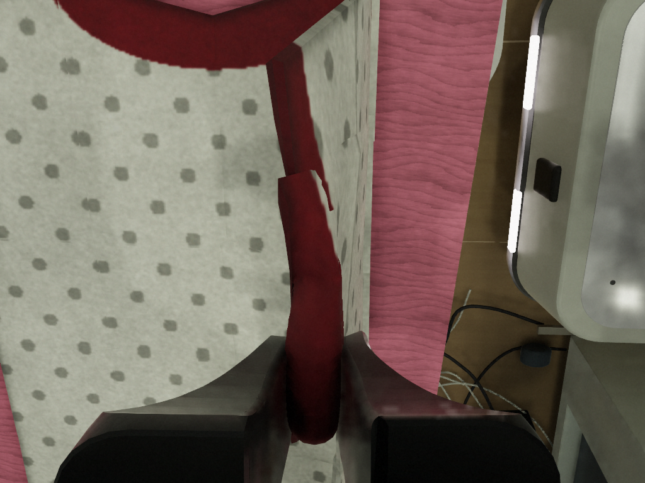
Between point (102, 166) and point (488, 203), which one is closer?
point (102, 166)

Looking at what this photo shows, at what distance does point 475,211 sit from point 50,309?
3.084 ft

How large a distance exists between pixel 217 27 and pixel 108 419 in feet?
0.765

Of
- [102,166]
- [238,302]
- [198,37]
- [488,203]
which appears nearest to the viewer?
[198,37]

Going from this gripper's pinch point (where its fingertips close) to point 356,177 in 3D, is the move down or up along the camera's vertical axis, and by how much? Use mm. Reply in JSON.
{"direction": "up", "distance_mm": 55}

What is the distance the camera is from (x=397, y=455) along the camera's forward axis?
67 millimetres

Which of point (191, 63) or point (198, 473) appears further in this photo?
point (191, 63)

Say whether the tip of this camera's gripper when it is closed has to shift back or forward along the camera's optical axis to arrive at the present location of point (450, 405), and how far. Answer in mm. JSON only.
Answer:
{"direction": "back", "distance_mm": 58}

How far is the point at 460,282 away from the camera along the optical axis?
1.194 meters

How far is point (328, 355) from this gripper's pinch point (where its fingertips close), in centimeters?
2.6

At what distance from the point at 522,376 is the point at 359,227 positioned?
1.156 meters

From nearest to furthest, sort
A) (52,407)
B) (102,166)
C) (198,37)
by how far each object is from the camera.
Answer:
(198,37)
(102,166)
(52,407)

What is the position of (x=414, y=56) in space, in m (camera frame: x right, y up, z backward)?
(0.044, 0.088, -0.266)

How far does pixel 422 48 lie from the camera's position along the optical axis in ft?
0.867

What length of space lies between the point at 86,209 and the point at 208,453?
0.269 m

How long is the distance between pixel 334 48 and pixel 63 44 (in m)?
0.183

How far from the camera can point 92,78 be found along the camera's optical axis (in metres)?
0.279

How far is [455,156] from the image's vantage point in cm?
28.1

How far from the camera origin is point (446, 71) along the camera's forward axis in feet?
0.876

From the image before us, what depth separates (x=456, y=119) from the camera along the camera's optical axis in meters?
0.275

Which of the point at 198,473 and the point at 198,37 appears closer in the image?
the point at 198,473

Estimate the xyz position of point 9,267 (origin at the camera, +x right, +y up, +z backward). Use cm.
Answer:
(-18.0, -1.5, -32.2)

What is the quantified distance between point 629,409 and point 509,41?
0.671m

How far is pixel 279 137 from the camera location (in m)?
0.123

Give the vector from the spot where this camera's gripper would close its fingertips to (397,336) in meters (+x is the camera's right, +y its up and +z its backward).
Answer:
(0.045, -0.020, -0.181)

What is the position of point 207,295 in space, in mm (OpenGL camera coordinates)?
(-65, -31, -317)

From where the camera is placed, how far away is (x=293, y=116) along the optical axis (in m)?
0.123
